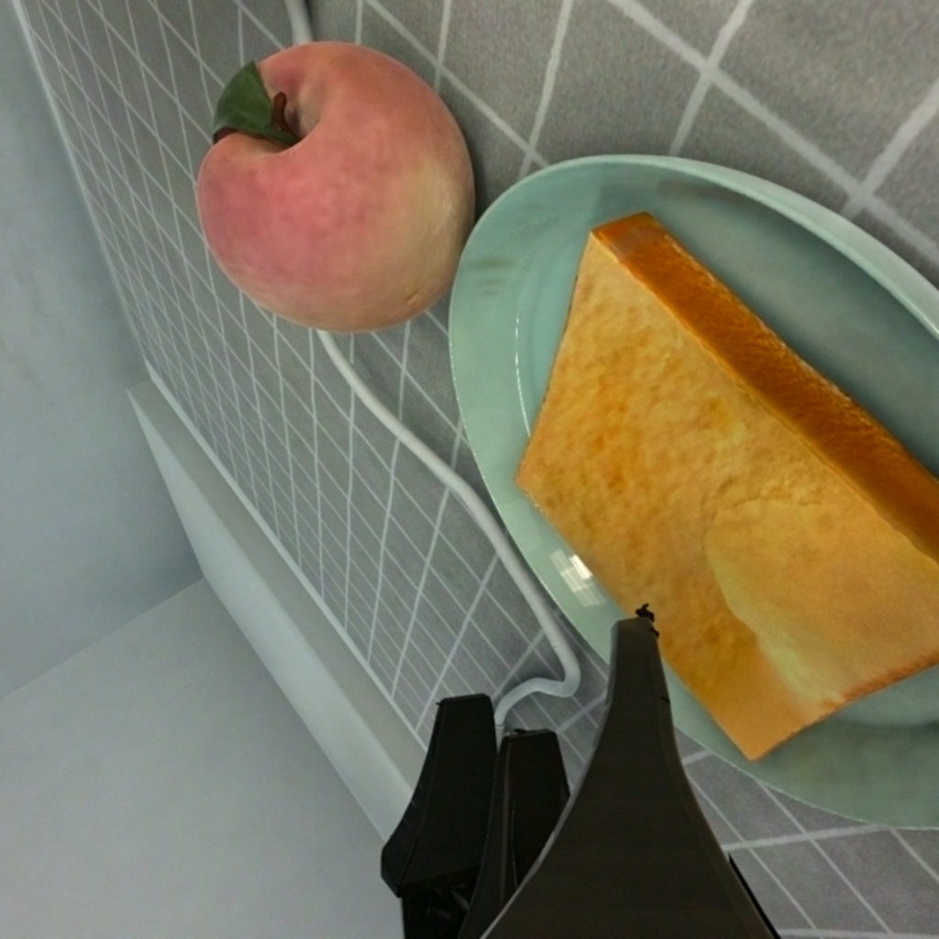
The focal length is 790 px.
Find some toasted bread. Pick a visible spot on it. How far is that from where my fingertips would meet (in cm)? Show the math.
Where the fingertips would meet: pixel (833, 668), depth ≈ 11.4 cm
Toasted bread: pixel (785, 549), depth ≈ 17.1 cm
Forward = object depth - fingertip depth = 17.1 - 11.4 = 5.7 cm
Right of the fingertips ≈ 1.6 cm
Down from the fingertips ≈ -1.1 cm
Straight-line distance = √(forward² + right² + down²) = √(5.7² + 1.6² + (-1.1)²) = 6.0 cm
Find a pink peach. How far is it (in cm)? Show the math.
Location: (304, 217)
Edges: (306, 327), (371, 48)
Apparent size = √((371 - 306)² + (327 - 48)²) = 286 px
True size ≈ 7.2 cm
Distance = focal length × true size / apparent size = 790 × 7.2 / 286 = 19.9 cm
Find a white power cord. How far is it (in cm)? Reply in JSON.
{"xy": [337, 351], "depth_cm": 34.2}
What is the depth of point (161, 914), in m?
1.161
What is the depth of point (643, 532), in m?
0.217
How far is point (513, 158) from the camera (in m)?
0.215
